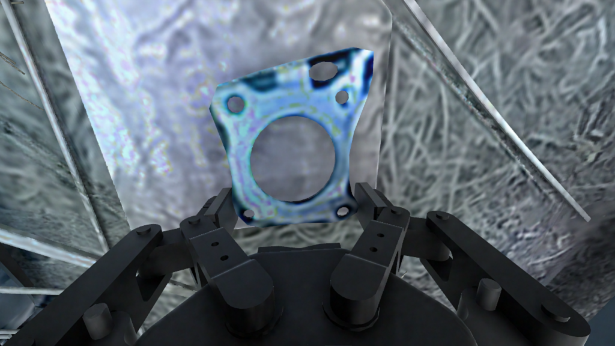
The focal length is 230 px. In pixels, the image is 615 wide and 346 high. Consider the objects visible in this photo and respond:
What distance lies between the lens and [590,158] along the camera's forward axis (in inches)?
8.33

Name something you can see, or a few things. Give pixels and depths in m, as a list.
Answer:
- long pale strip (41, 242): 0.141 m
- metal gasket (259, 92): 0.119 m

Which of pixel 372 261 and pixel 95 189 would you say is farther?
pixel 95 189

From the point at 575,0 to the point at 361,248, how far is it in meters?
0.245

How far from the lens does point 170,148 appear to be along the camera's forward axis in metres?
0.156

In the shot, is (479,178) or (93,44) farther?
(479,178)

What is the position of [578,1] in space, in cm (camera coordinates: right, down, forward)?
(19.4, -12.2, 16.6)

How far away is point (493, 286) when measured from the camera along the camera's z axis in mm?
66

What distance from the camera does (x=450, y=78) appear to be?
0.176 metres

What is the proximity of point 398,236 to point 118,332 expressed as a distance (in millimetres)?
88

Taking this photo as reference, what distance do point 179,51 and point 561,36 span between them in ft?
0.884

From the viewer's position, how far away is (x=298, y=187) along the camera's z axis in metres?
0.172

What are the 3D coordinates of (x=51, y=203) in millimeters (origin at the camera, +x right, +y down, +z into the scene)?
(-215, 25, 196)

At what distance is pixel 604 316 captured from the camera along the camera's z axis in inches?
8.31

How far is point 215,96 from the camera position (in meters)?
0.118

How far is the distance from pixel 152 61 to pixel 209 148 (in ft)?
0.192

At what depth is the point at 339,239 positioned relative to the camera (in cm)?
21.2

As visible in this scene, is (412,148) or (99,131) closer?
(99,131)
